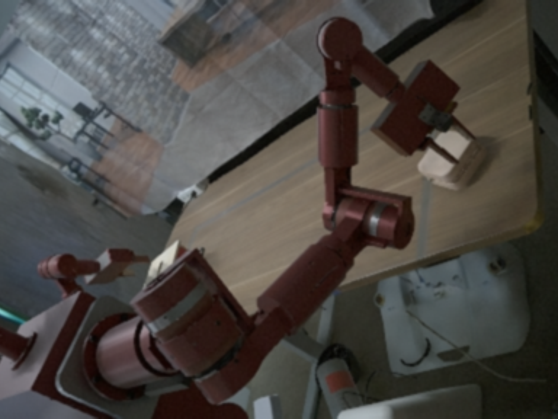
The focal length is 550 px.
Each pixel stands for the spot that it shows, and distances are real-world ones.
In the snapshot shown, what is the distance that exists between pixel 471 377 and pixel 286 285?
4.290ft

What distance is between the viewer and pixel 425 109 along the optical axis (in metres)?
0.898

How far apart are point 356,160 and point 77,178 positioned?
5.579 feet

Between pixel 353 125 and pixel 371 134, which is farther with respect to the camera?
pixel 371 134

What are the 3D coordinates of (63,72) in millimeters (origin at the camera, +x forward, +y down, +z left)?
(1866, -458, 720)

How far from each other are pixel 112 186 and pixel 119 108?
1.542 feet

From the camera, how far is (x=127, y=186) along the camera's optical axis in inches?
89.58

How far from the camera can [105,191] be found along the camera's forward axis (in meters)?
2.315

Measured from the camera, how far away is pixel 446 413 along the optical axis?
5.230 feet

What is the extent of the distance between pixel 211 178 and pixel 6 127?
802 millimetres

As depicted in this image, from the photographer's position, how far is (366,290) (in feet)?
8.153

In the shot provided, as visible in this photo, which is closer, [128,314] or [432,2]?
[128,314]

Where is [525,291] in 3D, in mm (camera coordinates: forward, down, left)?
(1834, 275, -826)

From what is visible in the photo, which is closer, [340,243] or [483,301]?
[340,243]

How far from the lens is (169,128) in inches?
76.58

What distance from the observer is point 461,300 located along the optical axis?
1935mm

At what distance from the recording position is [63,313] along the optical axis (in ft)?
2.886

